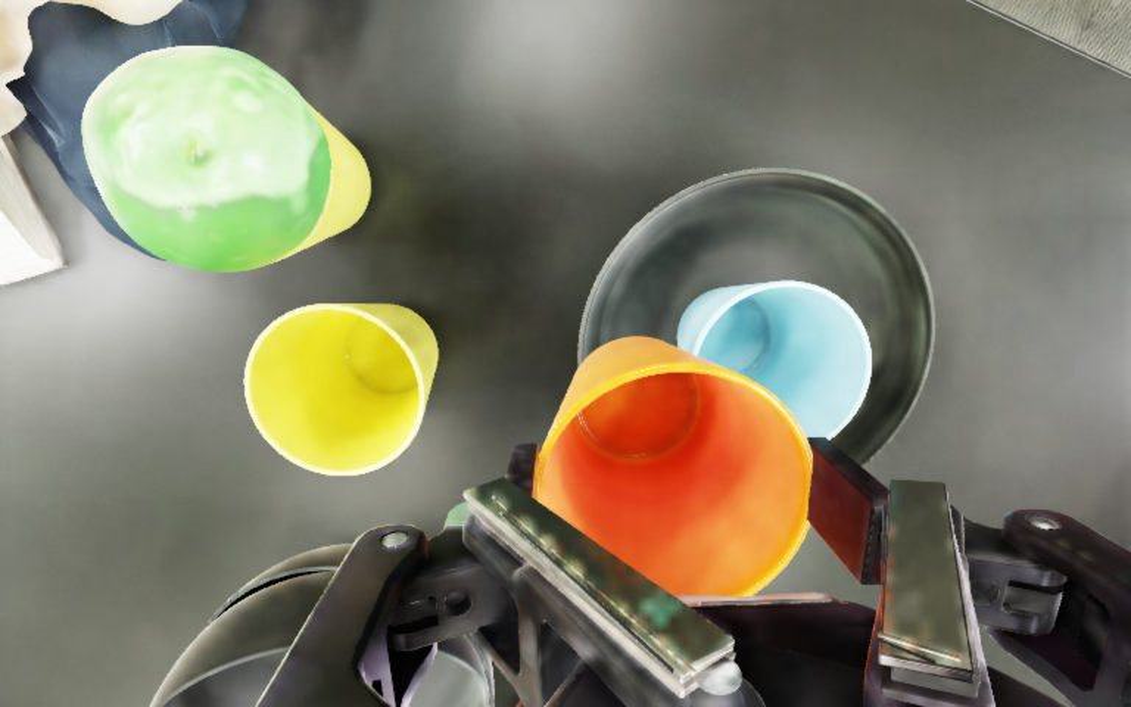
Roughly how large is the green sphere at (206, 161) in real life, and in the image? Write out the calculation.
Real span ≈ 7.6 cm
Edges: (206, 46), (206, 270)
Apparent span = 270 − 46 = 224 px
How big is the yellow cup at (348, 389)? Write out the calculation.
Real span ≈ 8.0 cm
Edges: (244, 389), (429, 389)
Apparent span = 429 − 244 = 185 px
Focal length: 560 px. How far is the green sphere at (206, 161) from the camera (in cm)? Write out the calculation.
Distance = focal length × real span ÷ apparent span = 560 × 7.6 ÷ 224 = 19.0 cm
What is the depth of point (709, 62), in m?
0.291
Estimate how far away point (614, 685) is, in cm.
7.4
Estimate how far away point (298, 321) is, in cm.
24.9
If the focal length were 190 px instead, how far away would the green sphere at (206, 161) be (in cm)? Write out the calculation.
Distance = focal length × real span ÷ apparent span = 190 × 7.6 ÷ 224 = 6.4 cm
